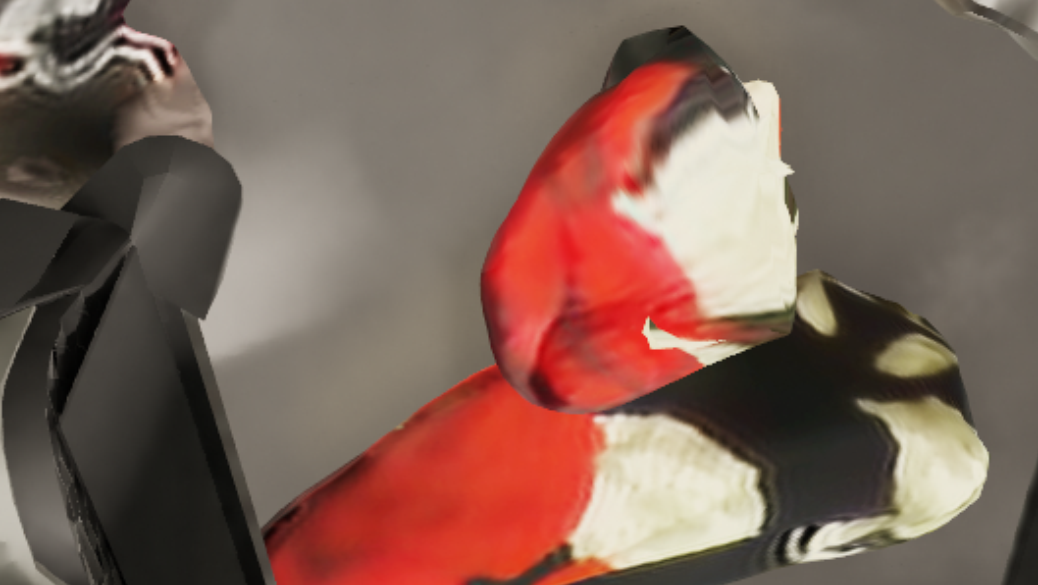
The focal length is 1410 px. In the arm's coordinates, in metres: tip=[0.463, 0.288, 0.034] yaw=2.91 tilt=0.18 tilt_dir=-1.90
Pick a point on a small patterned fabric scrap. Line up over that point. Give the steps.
Small patterned fabric scrap: pixel (668, 230)
Where the gripper would land: (663, 218)
Offset right in the image ≈ 0.000 m
Offset up in the image ≈ -0.002 m
Image right, in the arm's axes = (cos(yaw), sin(yaw)) = (cos(2.91), sin(2.91)) = (-0.973, 0.230)
Image up, in the arm's axes = (-sin(yaw), cos(yaw)) = (-0.230, -0.973)
Move = offset right × image right + offset up × image up = 0.000 × (-0.973, 0.230) + (-0.002) × (-0.230, -0.973) = (0.000, 0.002) m
Goal = tip + move = (0.463, 0.288) + (0.000, 0.002) = (0.463, 0.290) m
Length of the move = √(0.000² + 0.002²) = 0.002 m
Lined up before the move (within 0.02 m)? 0.002 < 0.02, so yes
